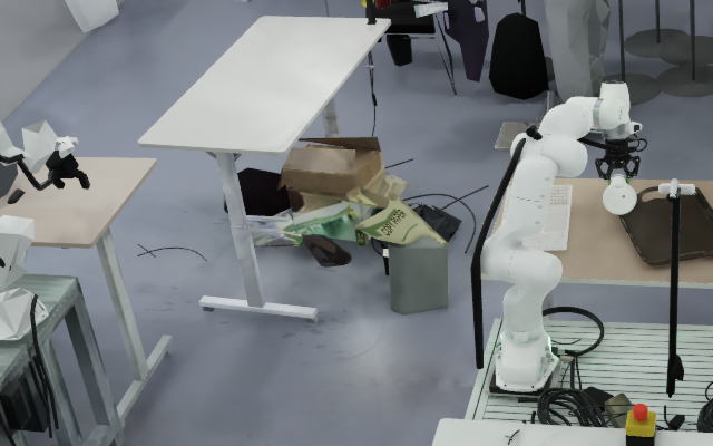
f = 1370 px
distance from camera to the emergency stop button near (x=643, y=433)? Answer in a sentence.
The camera is 11.7 feet from the emergency stop button near (x=643, y=433).
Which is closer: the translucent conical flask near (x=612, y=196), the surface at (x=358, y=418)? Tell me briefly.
It's the translucent conical flask near (x=612, y=196).
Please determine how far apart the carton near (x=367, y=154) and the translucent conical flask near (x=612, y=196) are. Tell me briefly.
Close to 6.7 feet.
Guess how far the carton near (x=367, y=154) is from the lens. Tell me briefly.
Roughly 20.1 feet from the viewpoint.
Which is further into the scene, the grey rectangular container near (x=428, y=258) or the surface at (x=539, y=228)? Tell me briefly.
The grey rectangular container near (x=428, y=258), by depth.
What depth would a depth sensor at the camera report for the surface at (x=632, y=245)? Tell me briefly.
That's 14.0 feet.
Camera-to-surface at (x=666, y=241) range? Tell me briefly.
13.9 feet or so.
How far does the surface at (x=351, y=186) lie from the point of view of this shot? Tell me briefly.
19.9 feet or so.
